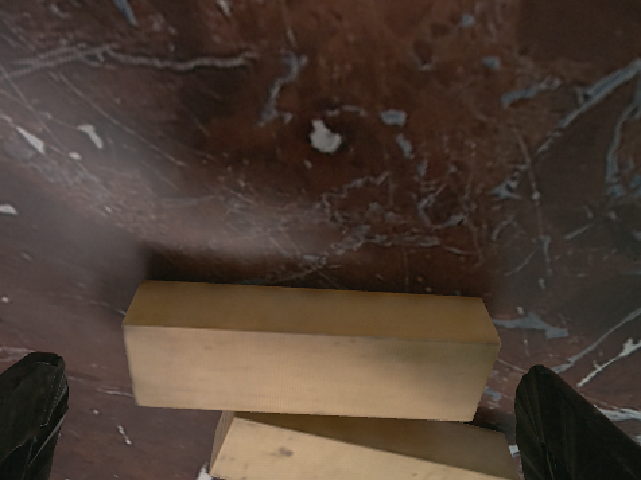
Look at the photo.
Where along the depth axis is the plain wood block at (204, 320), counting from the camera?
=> ~9.6 cm
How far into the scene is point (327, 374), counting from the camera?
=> ~10.2 cm
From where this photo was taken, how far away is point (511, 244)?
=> ~10.3 cm
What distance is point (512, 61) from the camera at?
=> ~8.3 cm
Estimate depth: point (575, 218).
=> ~10.0 cm
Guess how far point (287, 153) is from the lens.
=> ~9.1 cm
